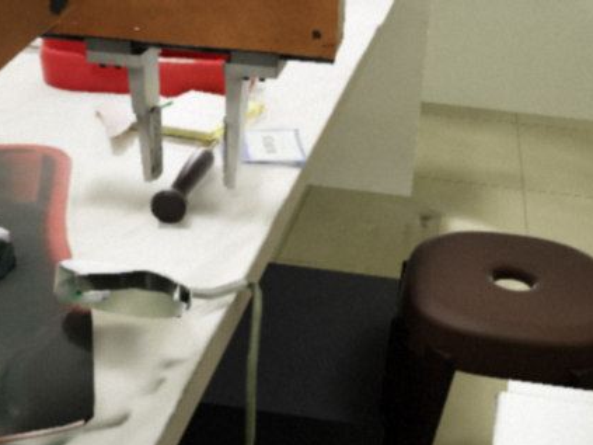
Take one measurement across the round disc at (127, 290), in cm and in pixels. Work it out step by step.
Actual size ≈ 5.5 cm
Edges: (54, 278), (192, 301)
Apparent size = √((192 − 54)² + (301 − 278)²) = 140 px
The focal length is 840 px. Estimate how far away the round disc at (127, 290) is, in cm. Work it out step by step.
Depth = focal length × actual size / apparent size = 840 × 5.5 / 140 = 33.0 cm
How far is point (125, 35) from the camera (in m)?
0.415
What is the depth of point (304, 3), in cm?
40.2
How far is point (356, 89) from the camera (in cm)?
223.1
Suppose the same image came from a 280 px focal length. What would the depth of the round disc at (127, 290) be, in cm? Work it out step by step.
Depth = focal length × actual size / apparent size = 280 × 5.5 / 140 = 11.0 cm
